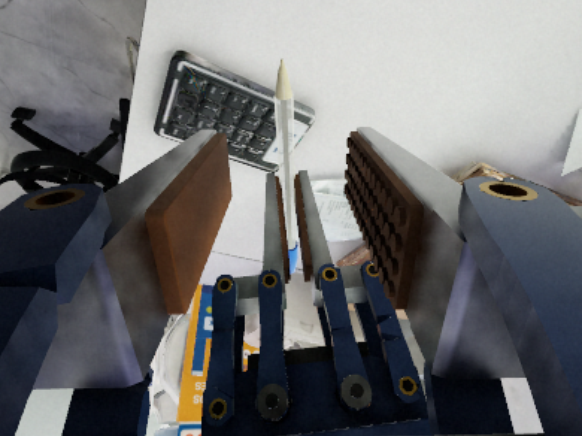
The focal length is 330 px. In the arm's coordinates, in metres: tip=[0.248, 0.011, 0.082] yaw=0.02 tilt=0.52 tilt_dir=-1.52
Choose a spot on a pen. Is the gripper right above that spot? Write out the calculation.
Pen: pixel (282, 114)
Where the gripper would land: (284, 78)
Error right in the image ~ -0.001 m
Error up in the image ~ -0.015 m
Image right, in the arm's axes = (cos(yaw), sin(yaw)) = (cos(0.02), sin(0.02)) = (1.000, 0.020)
Image up, in the arm's axes = (-sin(yaw), cos(yaw)) = (-0.020, 1.000)
Move = error right * image right + error up * image up = -0.001 * (1.000, 0.020) + (-0.015) * (-0.020, 1.000) = (-0.001, -0.015) m
New position = tip + move = (0.248, 0.011) + (-0.001, -0.015) = (0.247, -0.004) m
Length of the move = sqrt((-0.001)**2 + (-0.015)**2) = 0.015 m
Lined up (within 0.02 m)? 0.015 < 0.02, so yes
